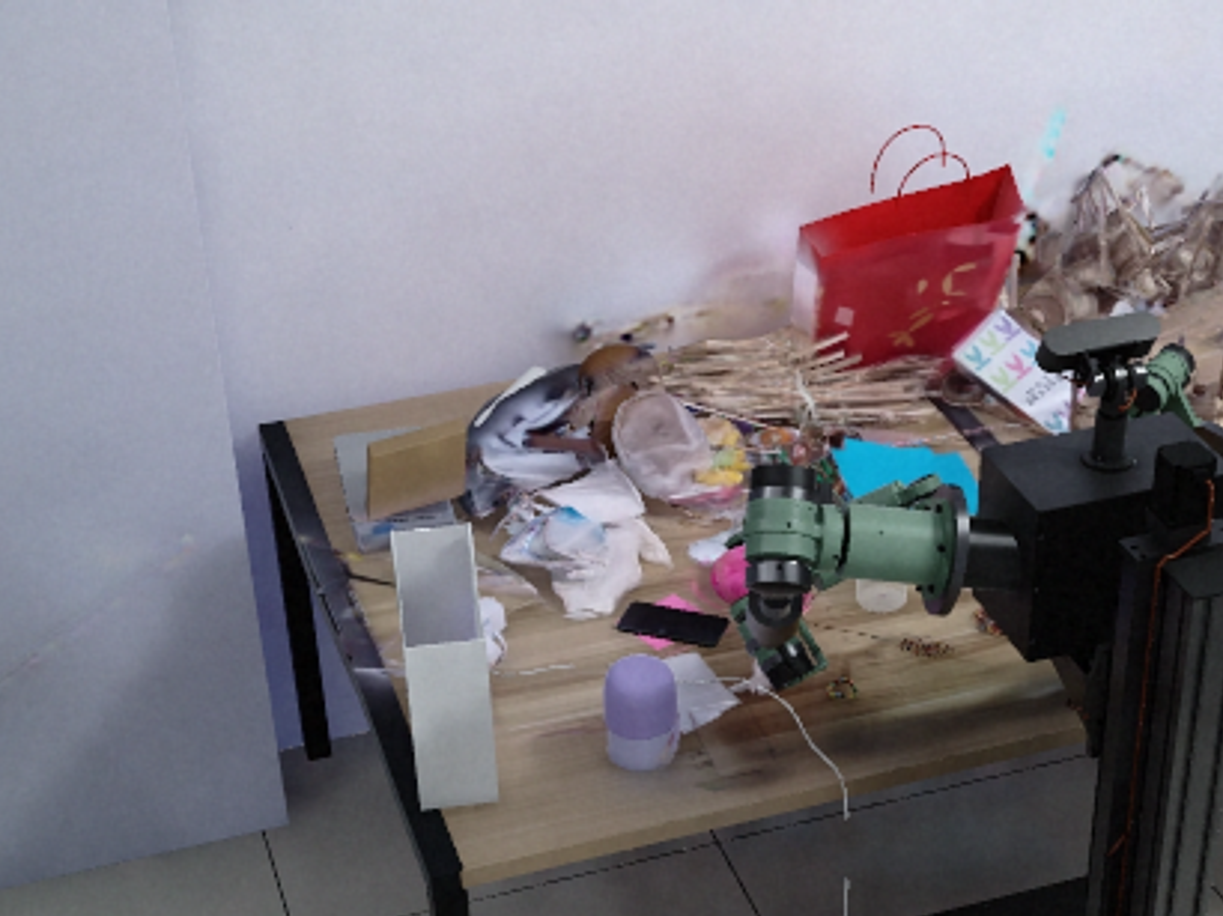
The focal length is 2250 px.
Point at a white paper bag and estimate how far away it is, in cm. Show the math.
Position in the image: (451, 681)
Endpoints: (431, 528), (461, 804)
Span in pixels = √((461 - 431)² + (804 - 528)²) = 278 px
Real span ≈ 41.1 cm
Depth = focal length × real span / span in pixels = 2250 × 41.1 / 278 = 332.6 cm
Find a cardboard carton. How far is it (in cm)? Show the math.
Position in the image: (395, 463)
Endpoints: (367, 482), (465, 456)
Span in pixels = √((465 - 367)² + (482 - 456)²) = 101 px
Real span ≈ 16.8 cm
Depth = focal length × real span / span in pixels = 2250 × 16.8 / 101 = 374.3 cm
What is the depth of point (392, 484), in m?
3.647
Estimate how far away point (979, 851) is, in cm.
417.8
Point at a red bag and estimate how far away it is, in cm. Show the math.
Position in the image: (914, 258)
Endpoints: (796, 267), (1008, 267)
Span in pixels = 1008 - 796 = 212 px
Real span ≈ 37.4 cm
Depth = focal length × real span / span in pixels = 2250 × 37.4 / 212 = 396.9 cm
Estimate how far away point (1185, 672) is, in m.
2.643
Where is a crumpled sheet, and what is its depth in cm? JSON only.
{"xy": [508, 458], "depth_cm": 375.7}
